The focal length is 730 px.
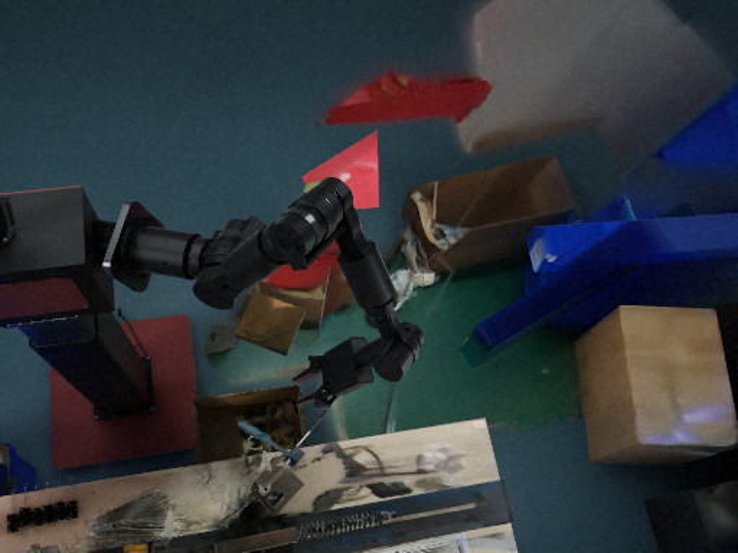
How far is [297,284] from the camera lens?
2169 mm

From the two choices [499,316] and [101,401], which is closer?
[101,401]

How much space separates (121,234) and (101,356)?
1.887 ft

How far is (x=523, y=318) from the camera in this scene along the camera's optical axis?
8.026 feet

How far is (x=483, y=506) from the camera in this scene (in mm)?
1771

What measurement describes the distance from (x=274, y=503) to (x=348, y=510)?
0.598 feet

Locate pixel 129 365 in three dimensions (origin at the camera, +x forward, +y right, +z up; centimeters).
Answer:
(214.9, -70.5, -26.0)

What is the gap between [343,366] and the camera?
146.1cm

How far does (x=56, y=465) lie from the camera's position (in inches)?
92.21

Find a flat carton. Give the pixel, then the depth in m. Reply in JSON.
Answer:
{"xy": [265, 317], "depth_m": 2.133}

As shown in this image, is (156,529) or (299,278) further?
(299,278)

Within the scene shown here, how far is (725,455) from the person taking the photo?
2.609 meters

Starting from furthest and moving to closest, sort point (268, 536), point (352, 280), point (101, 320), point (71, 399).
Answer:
point (71, 399) → point (101, 320) → point (268, 536) → point (352, 280)

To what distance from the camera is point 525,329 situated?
2483 mm

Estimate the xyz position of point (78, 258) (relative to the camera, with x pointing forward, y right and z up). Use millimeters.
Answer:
(1361, -540, 34)

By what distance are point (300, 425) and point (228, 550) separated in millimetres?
886

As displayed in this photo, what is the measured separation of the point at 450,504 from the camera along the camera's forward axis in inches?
69.45

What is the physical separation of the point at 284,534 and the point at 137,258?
672 millimetres
